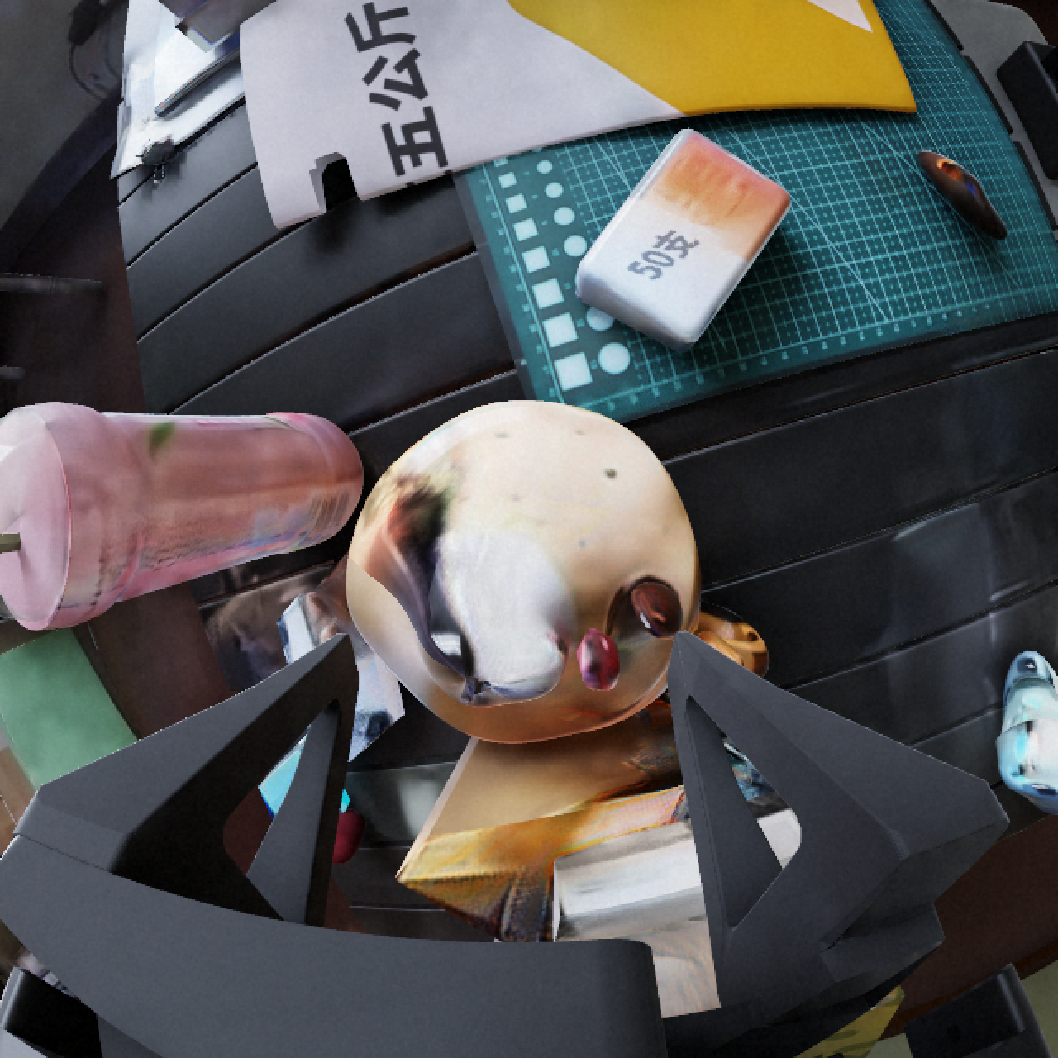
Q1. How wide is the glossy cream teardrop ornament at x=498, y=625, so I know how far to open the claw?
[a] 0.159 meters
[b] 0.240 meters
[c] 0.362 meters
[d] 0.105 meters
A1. d

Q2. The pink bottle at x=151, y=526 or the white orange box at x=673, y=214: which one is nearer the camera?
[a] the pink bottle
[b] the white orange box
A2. a

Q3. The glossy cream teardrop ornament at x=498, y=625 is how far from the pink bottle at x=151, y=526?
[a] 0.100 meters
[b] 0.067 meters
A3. a

